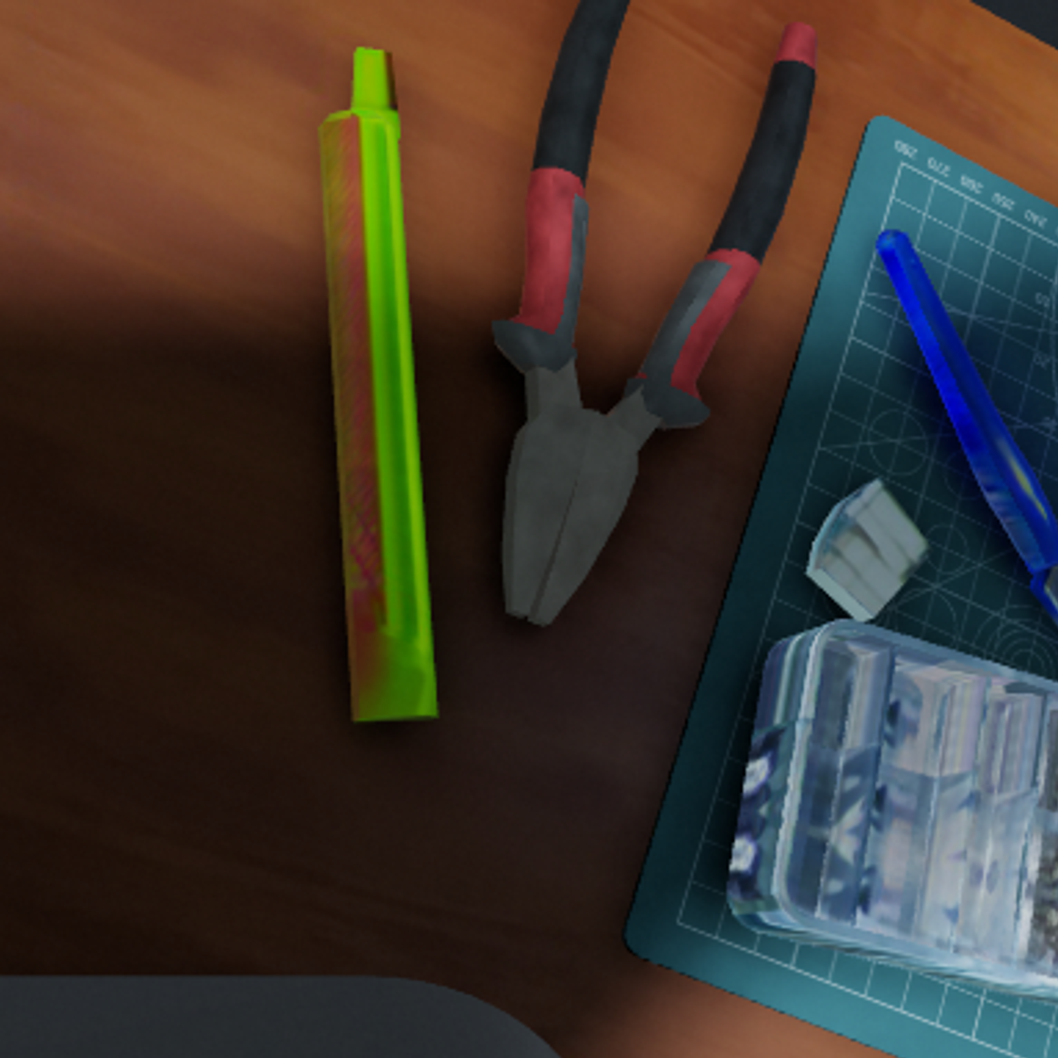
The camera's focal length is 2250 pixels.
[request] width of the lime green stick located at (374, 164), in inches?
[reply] 0.7 in
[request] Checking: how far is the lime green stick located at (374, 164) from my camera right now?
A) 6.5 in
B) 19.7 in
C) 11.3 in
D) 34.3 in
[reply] B) 19.7 in
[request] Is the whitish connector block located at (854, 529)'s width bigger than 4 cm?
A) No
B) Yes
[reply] A) No
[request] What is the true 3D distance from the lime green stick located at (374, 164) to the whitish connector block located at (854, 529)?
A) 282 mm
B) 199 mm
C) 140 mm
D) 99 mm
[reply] C) 140 mm
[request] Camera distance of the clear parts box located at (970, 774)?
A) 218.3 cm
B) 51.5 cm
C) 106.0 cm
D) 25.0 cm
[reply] B) 51.5 cm
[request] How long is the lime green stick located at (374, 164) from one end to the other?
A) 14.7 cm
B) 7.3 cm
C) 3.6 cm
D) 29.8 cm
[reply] A) 14.7 cm
